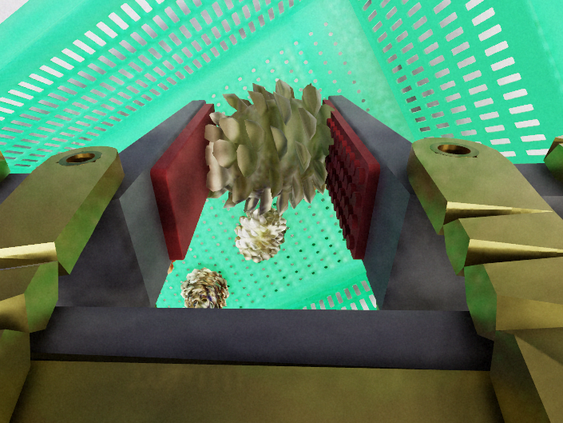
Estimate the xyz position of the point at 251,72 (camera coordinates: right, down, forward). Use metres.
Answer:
(-0.024, -0.103, 0.223)

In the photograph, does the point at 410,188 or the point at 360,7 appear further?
the point at 360,7

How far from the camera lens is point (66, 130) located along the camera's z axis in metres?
0.197

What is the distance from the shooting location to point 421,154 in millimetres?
44

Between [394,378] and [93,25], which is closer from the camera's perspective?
[394,378]

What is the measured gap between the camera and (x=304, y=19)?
215mm

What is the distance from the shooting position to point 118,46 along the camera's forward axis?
0.505 ft

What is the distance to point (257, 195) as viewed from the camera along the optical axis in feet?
0.307

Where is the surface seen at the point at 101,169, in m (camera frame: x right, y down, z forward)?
(-0.025, -0.006, 0.040)

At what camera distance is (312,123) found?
8.1cm

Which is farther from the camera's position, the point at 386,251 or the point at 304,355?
the point at 386,251

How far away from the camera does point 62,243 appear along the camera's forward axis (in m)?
0.027

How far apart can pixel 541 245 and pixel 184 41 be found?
201 millimetres

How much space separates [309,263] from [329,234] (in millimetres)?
29

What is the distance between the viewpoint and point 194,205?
7.4cm

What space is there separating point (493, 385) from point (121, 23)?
282 mm
